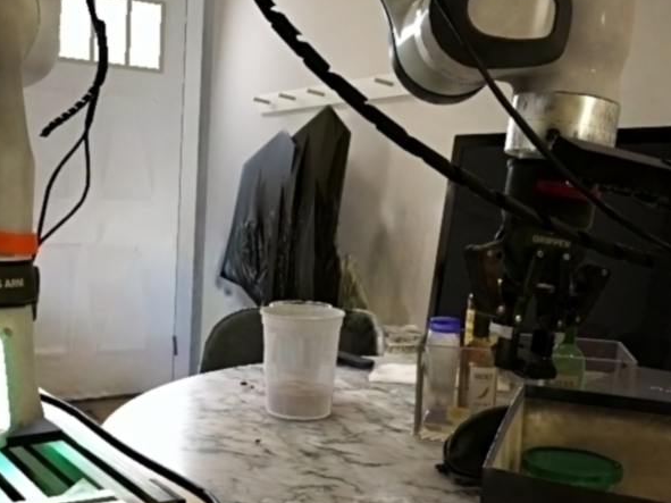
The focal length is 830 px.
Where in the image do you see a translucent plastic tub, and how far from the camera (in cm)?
(304, 358), 108.6 cm

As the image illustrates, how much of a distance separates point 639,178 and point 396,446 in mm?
500

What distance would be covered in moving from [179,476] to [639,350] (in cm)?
147.7

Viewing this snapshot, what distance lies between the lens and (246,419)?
1088 mm

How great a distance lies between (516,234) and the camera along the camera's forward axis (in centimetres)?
69.5

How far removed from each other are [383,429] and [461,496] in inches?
9.32

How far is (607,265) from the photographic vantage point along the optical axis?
1906mm

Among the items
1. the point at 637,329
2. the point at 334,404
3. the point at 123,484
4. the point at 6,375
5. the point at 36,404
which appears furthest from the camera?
the point at 637,329

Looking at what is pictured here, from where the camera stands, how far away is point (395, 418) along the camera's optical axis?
1.137 metres

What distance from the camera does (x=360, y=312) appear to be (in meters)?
1.888

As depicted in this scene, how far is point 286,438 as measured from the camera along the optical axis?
1.014 meters

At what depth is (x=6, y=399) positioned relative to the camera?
634mm

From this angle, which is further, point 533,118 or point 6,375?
point 533,118

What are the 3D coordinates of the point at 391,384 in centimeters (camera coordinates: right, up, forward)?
(8.9, -21.4, 134.0)

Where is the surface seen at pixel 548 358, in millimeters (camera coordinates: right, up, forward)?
(179, -90, 707)

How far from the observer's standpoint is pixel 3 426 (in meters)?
0.634

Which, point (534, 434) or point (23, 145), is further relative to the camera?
point (534, 434)

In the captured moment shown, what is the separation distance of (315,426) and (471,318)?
49.6 cm
